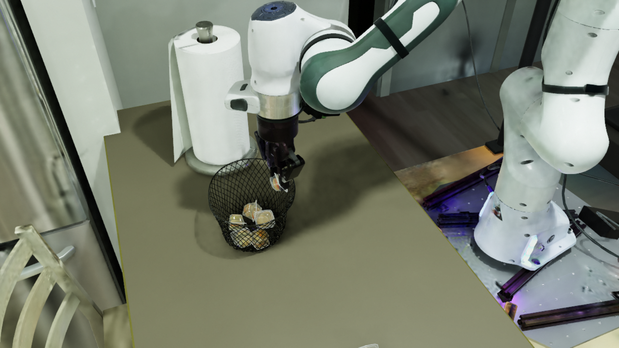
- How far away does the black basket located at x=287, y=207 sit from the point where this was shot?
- about 1.06 metres
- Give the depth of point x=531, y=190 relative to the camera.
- about 0.99 metres
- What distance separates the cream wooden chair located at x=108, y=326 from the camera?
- about 1.26 metres
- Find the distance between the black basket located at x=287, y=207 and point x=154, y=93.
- about 1.28 metres
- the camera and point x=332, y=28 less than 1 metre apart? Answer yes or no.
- yes
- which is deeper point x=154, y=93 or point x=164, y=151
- point x=154, y=93
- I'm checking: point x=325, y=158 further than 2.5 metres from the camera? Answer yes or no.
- no
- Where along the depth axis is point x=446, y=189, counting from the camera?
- about 1.29 metres
